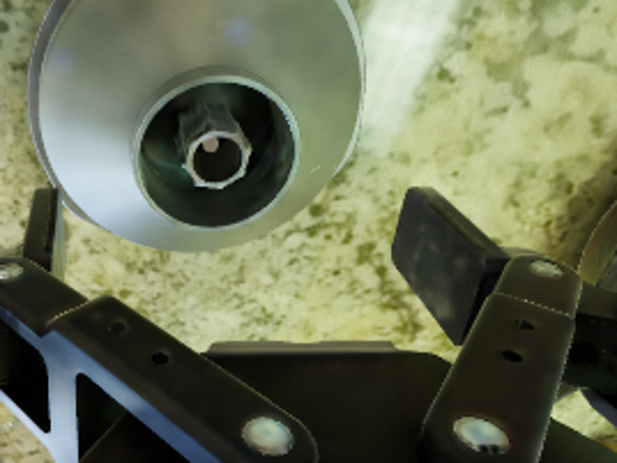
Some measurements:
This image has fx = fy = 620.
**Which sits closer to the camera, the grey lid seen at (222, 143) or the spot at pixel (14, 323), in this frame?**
The spot at pixel (14, 323).

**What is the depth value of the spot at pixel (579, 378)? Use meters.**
0.135 m.

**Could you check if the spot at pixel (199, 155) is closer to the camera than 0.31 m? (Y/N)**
Y.

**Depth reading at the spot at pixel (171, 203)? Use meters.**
0.216 m.

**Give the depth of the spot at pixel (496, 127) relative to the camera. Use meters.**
0.328 m.

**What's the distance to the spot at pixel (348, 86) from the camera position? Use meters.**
0.244 m.

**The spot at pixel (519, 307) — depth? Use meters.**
0.109 m.

